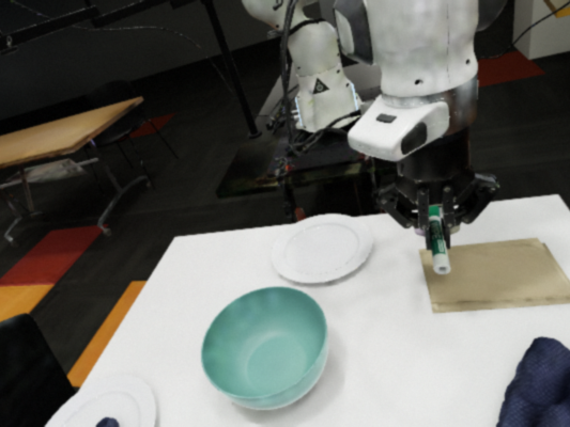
**ok so the teal bowl at pixel (277, 332) and the marker at pixel (441, 251), which one is further away from the camera in this shot**
The teal bowl

**How far into the scene is the spot at (320, 240), counting from the camera, in inches?**
27.8 inches

**The white plate at pixel (345, 241) vs the spot at (140, 375), which is nearer the lens?**
The spot at (140, 375)

**Please compare the spot at (387, 121) and the brown paper at pixel (502, 266) and say which is nearer to the camera.**
The spot at (387, 121)

**Which is the closer of the two, the spot at (412, 101) or the spot at (437, 375)?**
The spot at (412, 101)

**What's the distance from my viewpoint to the spot at (126, 376), in inches?**
21.7 inches

**What's the spatial distance between the teal bowl at pixel (277, 332) and the white plate at pixel (345, 241), in inches?**
8.6 inches

**Estimate the camera's range to the spot at (496, 394). (in inches)**
16.4 inches

